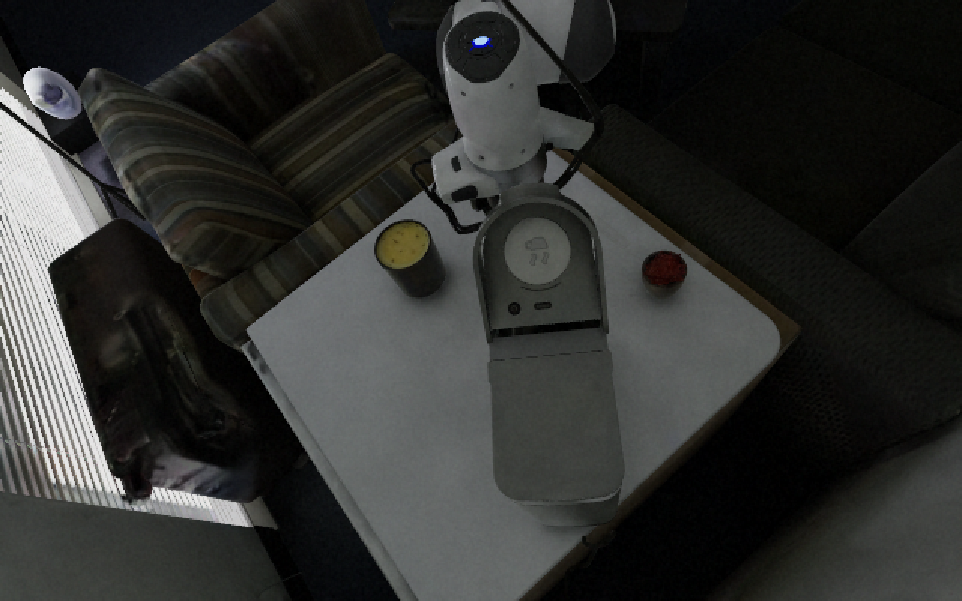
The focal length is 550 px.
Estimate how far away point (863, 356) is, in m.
0.784
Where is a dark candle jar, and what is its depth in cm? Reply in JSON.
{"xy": [403, 262], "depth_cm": 81.8}
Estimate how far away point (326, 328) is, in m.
0.906
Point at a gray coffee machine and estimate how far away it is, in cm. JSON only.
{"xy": [550, 416], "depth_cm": 47.6}
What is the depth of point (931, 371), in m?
0.747
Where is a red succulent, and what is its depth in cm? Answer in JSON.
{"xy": [660, 268], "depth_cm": 76.5}
